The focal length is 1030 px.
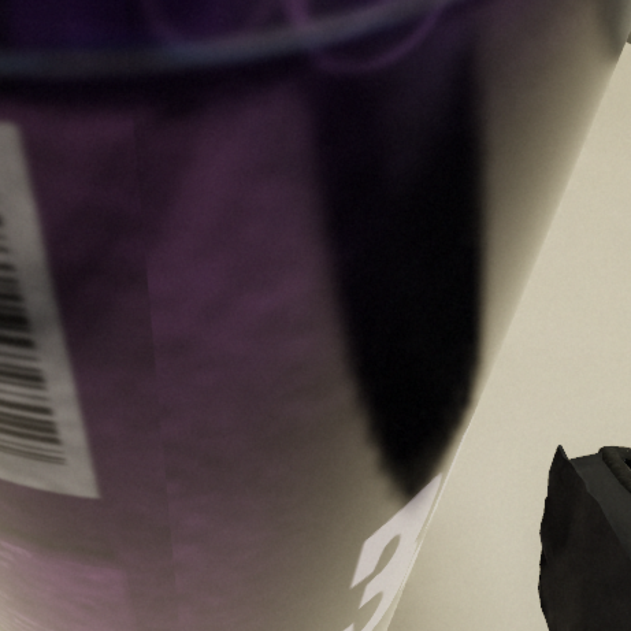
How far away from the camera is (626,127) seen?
0.810 feet

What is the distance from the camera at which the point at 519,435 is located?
198 mm

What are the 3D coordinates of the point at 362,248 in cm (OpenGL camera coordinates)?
(0.2, 0.3, -4.7)

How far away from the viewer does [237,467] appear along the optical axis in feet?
0.196

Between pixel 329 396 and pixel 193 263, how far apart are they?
1.6 centimetres

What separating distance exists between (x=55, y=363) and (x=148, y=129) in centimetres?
1.6

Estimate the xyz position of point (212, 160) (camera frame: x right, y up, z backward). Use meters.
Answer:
(-0.004, 0.006, -0.039)

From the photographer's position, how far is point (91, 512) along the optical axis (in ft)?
0.207

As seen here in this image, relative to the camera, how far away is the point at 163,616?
7.8cm

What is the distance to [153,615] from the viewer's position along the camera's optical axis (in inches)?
3.08

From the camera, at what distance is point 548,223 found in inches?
2.55

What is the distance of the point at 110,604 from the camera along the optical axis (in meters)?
0.077

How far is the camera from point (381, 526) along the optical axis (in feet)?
0.264

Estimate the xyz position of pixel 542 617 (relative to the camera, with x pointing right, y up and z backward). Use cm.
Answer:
(3.8, -5.1, -17.8)
